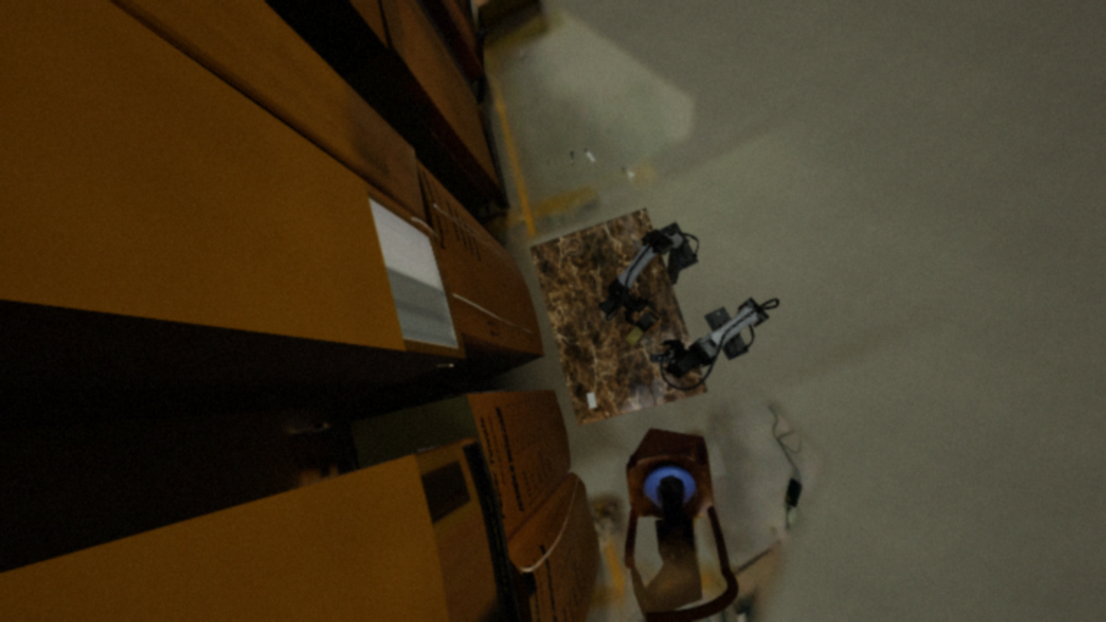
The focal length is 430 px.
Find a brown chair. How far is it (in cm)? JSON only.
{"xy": [670, 585], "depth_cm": 187.0}
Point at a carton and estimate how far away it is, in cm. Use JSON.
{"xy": [252, 56], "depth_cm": 93.5}
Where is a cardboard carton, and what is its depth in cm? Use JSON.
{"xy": [550, 543], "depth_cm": 167.3}
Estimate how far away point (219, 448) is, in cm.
111.5
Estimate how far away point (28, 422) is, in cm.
78.2
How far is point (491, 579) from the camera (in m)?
1.213
